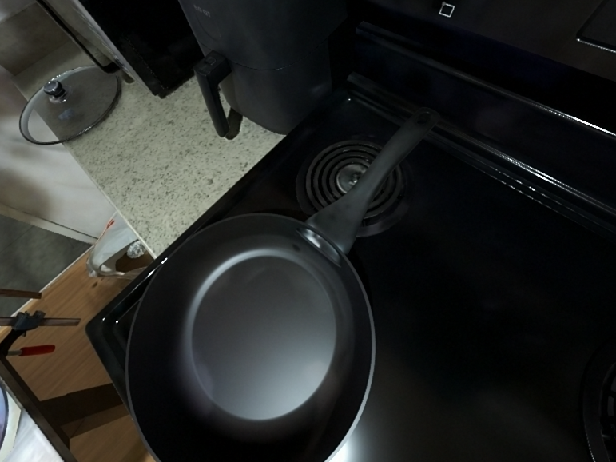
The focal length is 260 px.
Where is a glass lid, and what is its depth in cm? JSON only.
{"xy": [44, 124], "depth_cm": 61.1}
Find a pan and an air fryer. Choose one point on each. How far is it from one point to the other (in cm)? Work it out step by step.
Pan: pixel (294, 310), depth: about 32.8 cm
Air fryer: pixel (283, 89), depth: about 41.3 cm
Offset in the image plane: about 31.8 cm
Depth offset = 41.3 - 32.8 = 8.5 cm
Total distance = sqrt(offset in the image plane^2 + depth offset^2) = sqrt(31.8^2 + 8.5^2) = 32.9 cm
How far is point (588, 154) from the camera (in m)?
0.306
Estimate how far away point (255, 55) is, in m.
0.368
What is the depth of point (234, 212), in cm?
41.4
